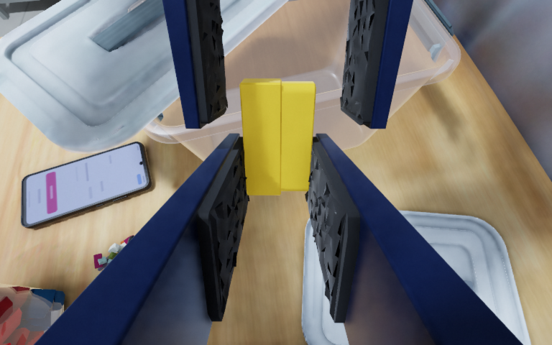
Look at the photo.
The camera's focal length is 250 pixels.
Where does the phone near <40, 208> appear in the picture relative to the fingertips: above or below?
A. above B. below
B
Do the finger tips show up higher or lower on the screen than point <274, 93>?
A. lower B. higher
A
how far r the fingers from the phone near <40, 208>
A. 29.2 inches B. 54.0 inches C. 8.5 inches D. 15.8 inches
D
